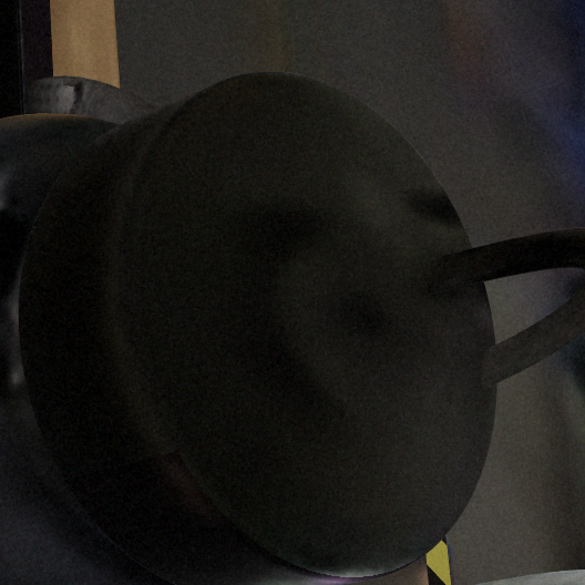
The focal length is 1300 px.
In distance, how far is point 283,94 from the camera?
0.586 feet

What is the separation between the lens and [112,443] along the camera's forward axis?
158 millimetres

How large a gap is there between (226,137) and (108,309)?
29 millimetres

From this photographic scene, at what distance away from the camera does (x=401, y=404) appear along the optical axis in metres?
0.18

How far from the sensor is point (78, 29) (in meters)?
0.43

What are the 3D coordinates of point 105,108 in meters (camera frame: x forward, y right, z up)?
(0.325, -0.045, 0.045)

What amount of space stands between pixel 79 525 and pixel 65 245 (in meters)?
0.04

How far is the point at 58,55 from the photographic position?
0.42 meters

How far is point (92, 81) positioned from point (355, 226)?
0.17 meters

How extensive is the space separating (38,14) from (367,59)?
5.744ft

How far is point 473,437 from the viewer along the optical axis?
19.1 centimetres

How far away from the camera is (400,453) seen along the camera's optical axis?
0.586 feet

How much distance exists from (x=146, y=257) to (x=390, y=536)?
5.1cm

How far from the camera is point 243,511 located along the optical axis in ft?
0.52

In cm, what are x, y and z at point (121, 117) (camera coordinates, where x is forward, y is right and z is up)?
(32.1, -4.1, 4.2)

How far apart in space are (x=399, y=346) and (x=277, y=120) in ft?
0.12

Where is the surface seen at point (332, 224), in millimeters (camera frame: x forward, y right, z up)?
(179, 6, 9)

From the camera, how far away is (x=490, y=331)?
199 millimetres
